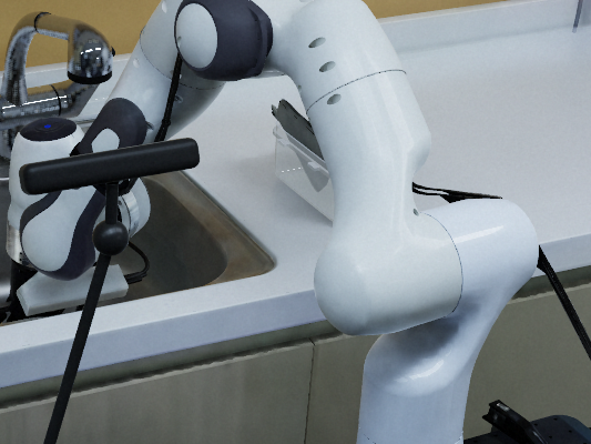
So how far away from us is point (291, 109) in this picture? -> 9.2 ft
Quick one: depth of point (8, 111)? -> 9.4 ft
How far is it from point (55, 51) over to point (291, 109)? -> 1.3 ft
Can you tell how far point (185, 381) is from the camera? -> 8.5 ft
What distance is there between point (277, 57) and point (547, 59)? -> 3.9 ft
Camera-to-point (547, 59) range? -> 10.9 ft
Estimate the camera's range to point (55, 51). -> 9.9 ft
